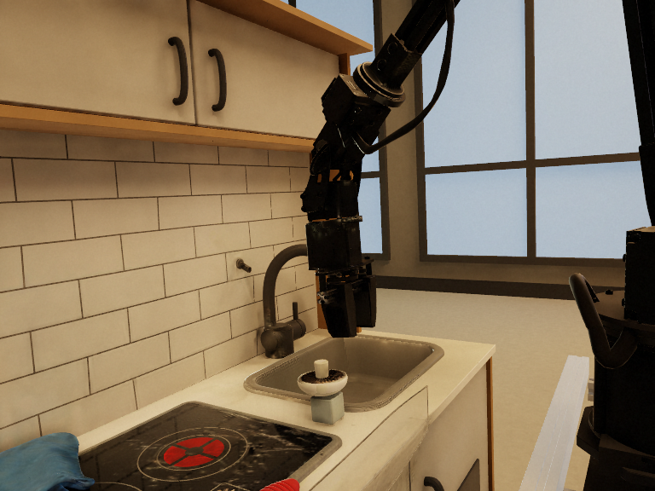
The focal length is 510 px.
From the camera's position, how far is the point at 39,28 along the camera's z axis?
15.32 inches

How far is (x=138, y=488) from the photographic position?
384mm

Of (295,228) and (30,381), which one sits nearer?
(30,381)

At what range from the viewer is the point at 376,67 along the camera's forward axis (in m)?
0.414

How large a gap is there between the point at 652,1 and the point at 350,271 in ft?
0.964

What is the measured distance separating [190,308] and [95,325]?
0.123 meters

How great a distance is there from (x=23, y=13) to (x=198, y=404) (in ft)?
1.261

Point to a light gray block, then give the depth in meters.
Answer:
(326, 411), 0.482 meters

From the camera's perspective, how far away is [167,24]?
0.492 meters

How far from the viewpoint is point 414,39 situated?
0.389 meters

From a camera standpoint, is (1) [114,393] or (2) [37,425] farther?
(1) [114,393]

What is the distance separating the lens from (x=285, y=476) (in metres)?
0.391

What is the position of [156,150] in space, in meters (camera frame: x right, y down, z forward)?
(-0.186, -0.104, 0.560)

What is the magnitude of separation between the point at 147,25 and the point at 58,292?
0.258 metres

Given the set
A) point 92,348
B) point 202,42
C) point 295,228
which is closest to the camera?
point 92,348

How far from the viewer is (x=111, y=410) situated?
51.6 cm

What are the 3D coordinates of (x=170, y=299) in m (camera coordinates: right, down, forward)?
(-0.177, 0.061, 0.579)

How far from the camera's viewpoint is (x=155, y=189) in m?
0.559
